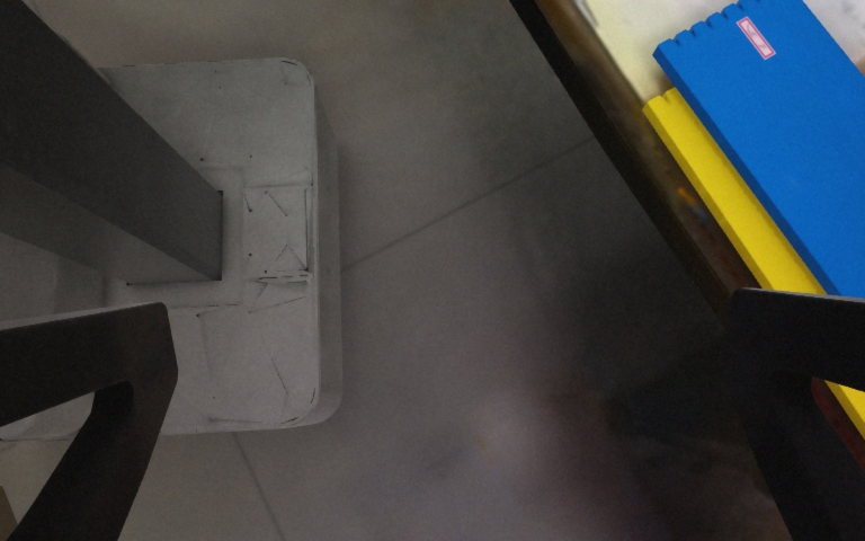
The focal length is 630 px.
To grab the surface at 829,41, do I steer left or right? right
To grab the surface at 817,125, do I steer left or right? right
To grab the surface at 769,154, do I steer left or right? right
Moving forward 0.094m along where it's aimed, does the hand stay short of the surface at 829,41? yes
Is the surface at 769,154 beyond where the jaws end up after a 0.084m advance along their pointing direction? yes
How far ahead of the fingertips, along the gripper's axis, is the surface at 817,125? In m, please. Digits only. 0.207
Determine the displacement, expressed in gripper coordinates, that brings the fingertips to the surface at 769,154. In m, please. right 0.154, down 0.016 and forward 0.198
